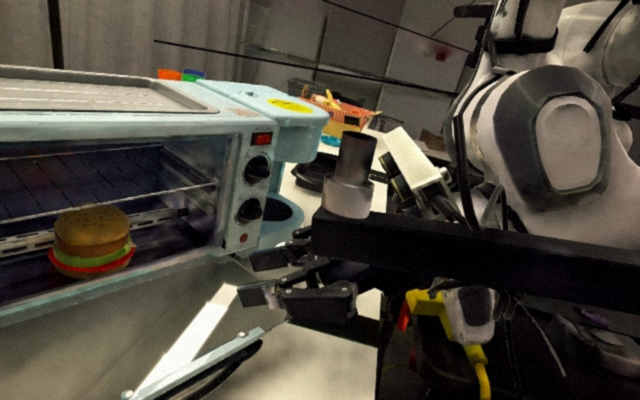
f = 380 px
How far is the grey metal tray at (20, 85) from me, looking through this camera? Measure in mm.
361 millimeters
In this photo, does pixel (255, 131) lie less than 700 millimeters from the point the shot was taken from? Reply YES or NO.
YES
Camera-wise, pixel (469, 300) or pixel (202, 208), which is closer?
pixel (469, 300)
